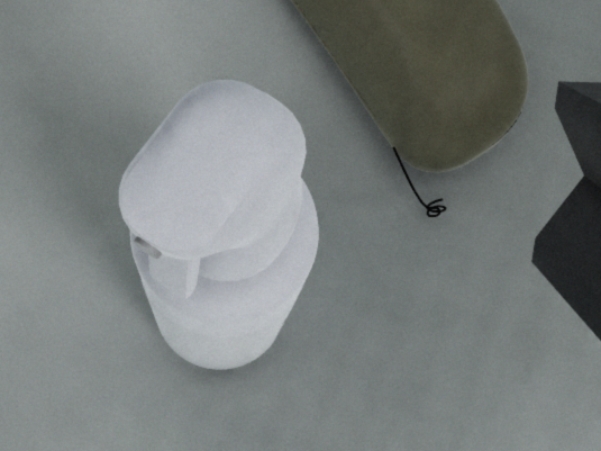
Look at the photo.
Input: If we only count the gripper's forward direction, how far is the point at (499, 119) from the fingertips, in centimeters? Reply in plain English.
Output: Only counting the approach direction, the point at (499, 119) is forward of the fingertip plane by 30 cm.
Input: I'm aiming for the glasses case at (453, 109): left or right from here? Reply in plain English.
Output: Relative to the end effector, the glasses case at (453, 109) falls on the right.
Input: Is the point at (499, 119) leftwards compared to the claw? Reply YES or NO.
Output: NO
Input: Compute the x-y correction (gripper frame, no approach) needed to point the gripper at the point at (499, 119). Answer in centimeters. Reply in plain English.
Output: The in-plane displacement from the gripper axis to the point at (499, 119) amounts to 13 cm to the right and 7 cm down.
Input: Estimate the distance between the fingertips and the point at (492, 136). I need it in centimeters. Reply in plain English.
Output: The distance separating the point at (492, 136) from the fingertips is 34 cm.
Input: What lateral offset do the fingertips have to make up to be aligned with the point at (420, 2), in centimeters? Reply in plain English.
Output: With respect to the gripper tips, the lateral displacement of the point at (420, 2) is 9 cm to the right.
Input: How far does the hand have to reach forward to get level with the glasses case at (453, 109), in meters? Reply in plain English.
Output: Looking down the gripper's axis, the fingertips are behind the glasses case at (453, 109) by 0.29 m.
